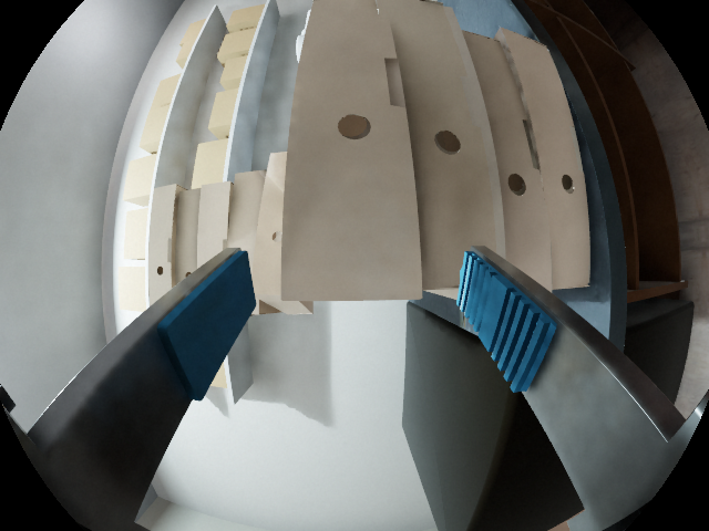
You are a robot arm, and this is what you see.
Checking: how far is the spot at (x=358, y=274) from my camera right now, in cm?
About 10.7 cm
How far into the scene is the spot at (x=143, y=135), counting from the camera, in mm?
About 923 mm
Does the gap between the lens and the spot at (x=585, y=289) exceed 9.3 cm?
Yes
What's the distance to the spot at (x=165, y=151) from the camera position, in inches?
About 36.6 in
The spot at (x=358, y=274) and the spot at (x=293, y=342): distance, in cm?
About 111.2 cm
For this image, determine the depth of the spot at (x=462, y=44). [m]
About 0.135 m
